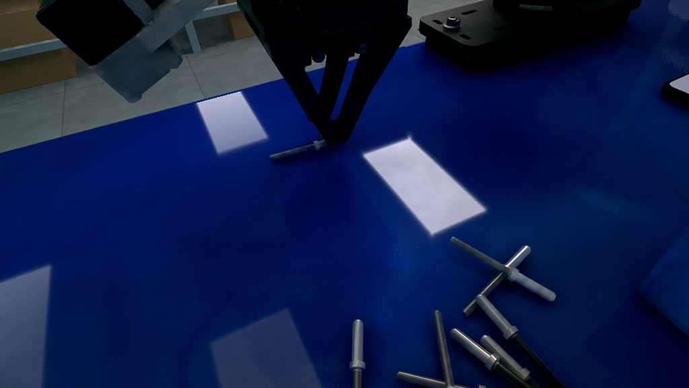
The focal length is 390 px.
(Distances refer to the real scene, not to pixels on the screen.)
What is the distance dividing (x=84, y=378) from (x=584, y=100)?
1.067 ft

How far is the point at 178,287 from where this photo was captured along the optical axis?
17.9 centimetres

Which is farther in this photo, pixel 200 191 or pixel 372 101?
pixel 372 101

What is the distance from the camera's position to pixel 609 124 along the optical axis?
25.2 centimetres

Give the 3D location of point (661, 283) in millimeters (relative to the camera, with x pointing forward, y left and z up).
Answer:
(154, -125, -35)

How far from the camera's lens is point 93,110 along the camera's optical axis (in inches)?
69.72

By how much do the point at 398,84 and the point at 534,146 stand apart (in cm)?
11.2

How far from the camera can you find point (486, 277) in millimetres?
175

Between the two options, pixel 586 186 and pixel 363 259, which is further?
pixel 586 186

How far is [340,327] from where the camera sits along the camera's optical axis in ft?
0.529

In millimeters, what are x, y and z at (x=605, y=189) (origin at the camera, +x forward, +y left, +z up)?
(211, -141, 2)

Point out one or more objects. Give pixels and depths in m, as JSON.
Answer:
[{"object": "collared rod", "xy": [318, 143], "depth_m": 0.243}]

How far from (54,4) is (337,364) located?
6.77 inches

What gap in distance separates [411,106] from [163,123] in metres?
0.176

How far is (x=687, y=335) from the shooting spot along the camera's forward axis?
15.2cm

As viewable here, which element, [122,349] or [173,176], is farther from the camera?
[173,176]

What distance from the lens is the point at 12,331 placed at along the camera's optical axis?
16.7cm

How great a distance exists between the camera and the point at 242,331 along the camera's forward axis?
0.162 meters
